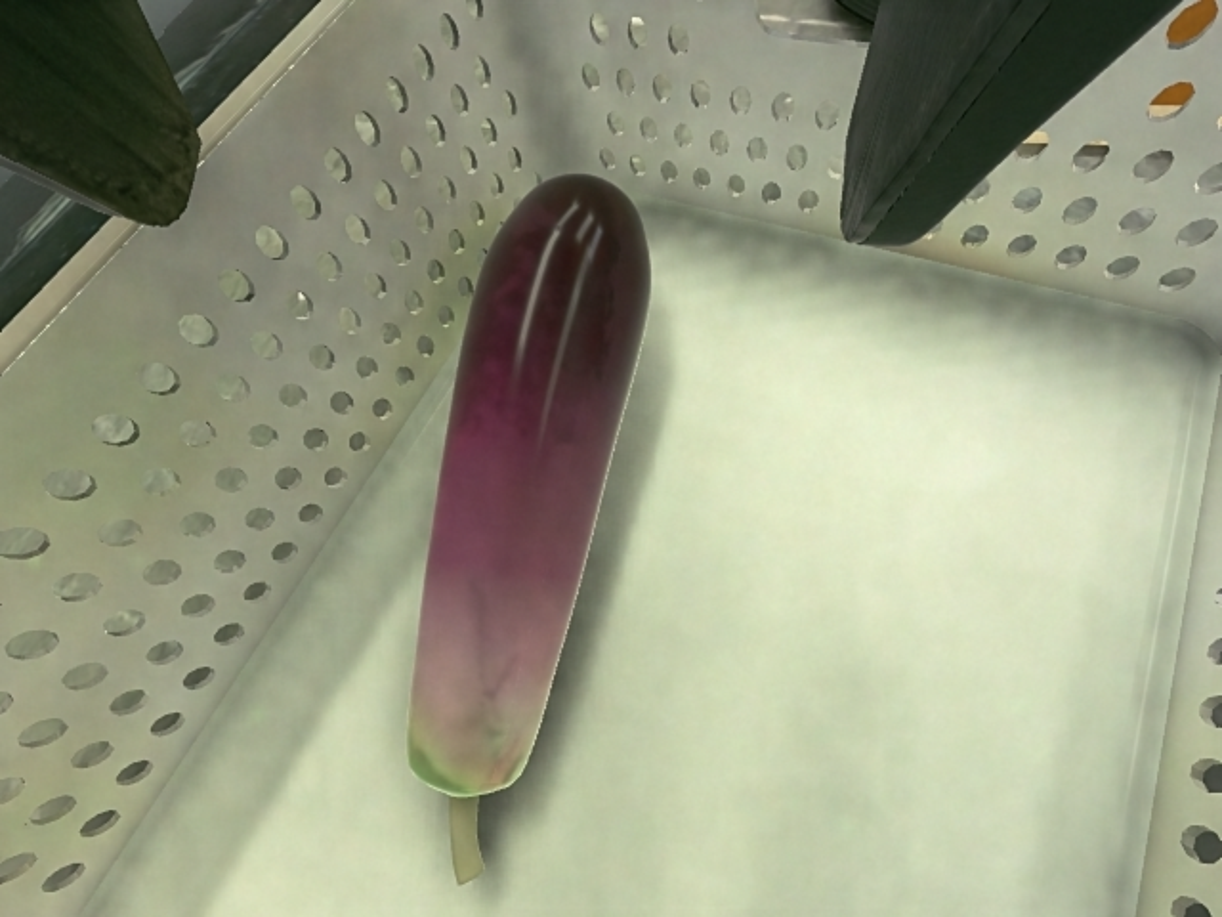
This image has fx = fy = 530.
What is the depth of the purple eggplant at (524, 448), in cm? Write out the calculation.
True span: about 13.8 cm
Opposite edges: (439, 790), (593, 176)
Span in the image = sqrt((593 - 439)^2 + (790 - 176)^2) = 633 px
Depth = focal length * true span / span in the image = 530 * 13.8 / 633 = 11.6 cm
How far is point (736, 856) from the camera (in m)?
0.106
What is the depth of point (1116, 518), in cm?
11.9
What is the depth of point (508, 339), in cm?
11.8
